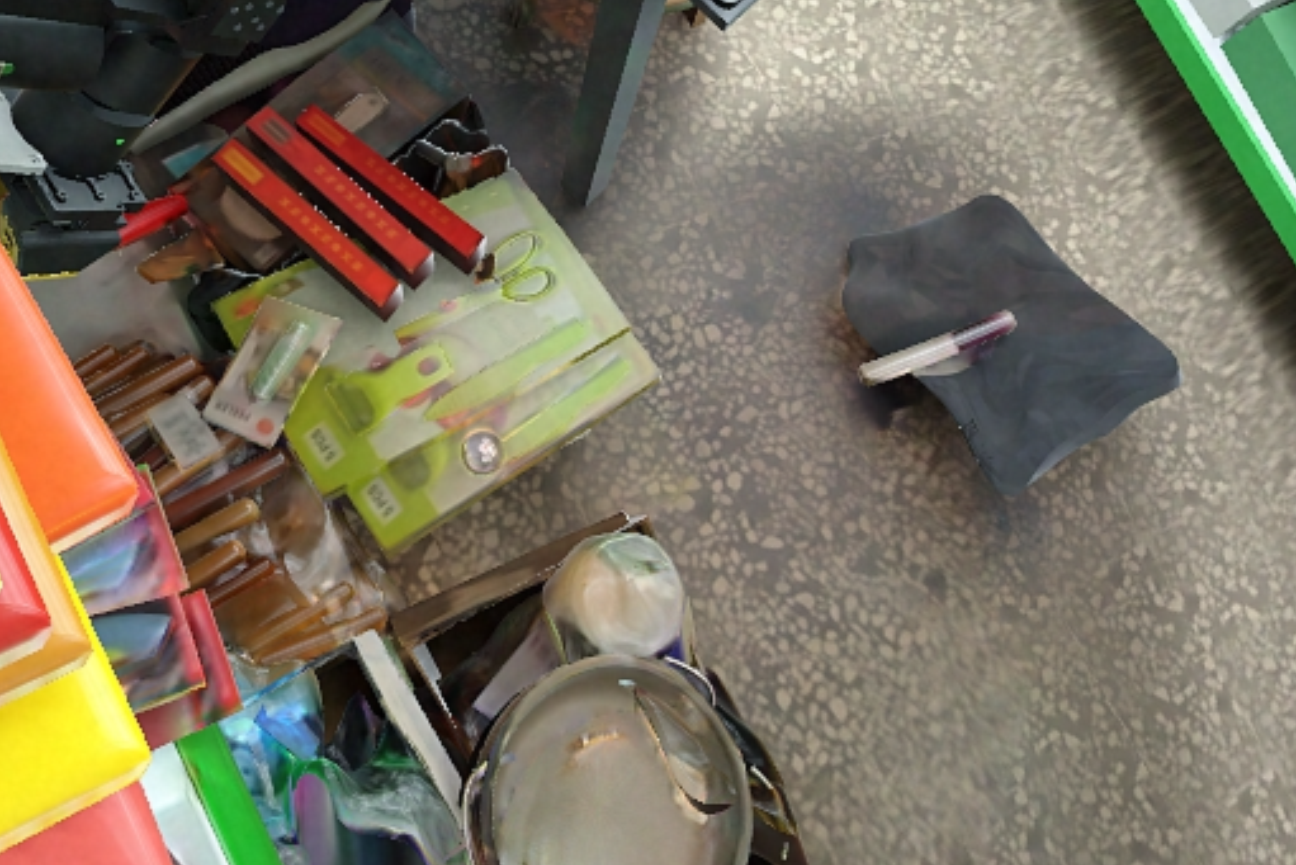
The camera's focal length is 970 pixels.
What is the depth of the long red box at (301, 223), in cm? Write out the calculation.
Actual size ≈ 21.3 cm
Edges: (219, 150), (397, 308)
Apparent size = sqrt((397 - 219)^2 + (308 - 150)^2) = 238 px
Depth = focal length * actual size / apparent size = 970 * 21.3 / 238 = 86.8 cm
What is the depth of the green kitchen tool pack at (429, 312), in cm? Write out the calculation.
Actual size ≈ 28.5 cm
Edges: (312, 378), (567, 236)
Apparent size = sqrt((567 - 312)^2 + (378 - 236)^2) = 292 px
Depth = focal length * actual size / apparent size = 970 * 28.5 / 292 = 94.7 cm
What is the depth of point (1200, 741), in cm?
127.0
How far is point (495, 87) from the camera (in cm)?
126.0
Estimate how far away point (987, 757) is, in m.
1.21
